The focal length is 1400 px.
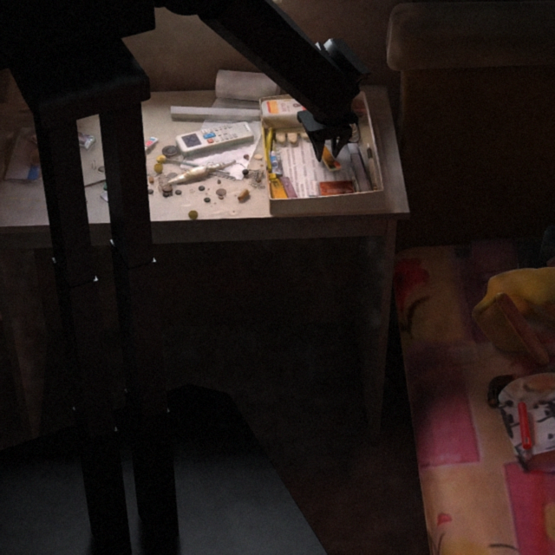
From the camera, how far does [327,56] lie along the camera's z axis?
7.228 ft

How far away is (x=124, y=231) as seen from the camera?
2065mm

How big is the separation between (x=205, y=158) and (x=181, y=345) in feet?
2.39

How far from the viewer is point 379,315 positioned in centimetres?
282.7

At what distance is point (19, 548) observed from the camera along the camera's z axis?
2581 mm

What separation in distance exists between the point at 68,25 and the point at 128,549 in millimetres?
1069

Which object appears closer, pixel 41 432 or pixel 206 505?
pixel 206 505

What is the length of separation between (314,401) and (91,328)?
3.651ft

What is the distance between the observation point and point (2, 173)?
2.67 metres

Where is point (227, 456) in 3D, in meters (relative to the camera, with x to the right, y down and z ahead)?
(-0.098, 0.350, 2.739)

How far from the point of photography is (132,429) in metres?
2.44

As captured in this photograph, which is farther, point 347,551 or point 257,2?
point 347,551

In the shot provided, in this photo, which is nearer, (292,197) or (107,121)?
(107,121)

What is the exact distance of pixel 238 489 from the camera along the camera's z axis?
2681 millimetres

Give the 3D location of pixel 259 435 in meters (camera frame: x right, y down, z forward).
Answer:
(-0.039, 0.351, 3.109)

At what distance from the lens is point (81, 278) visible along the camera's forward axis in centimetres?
208.1

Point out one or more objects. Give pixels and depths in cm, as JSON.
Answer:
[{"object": "cream tray", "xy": [356, 199], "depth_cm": 257.2}, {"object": "long narrow white box", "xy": [218, 115], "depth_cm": 278.2}, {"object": "white remote control", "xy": [207, 135], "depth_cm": 272.2}]

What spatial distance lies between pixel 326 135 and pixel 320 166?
0.295 feet
